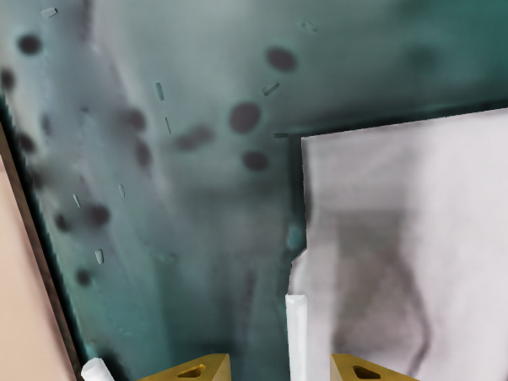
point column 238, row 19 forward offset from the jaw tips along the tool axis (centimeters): 0.6
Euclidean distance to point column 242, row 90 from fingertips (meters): 0.074
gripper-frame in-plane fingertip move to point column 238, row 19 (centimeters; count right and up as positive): [-0.9, 8.8]
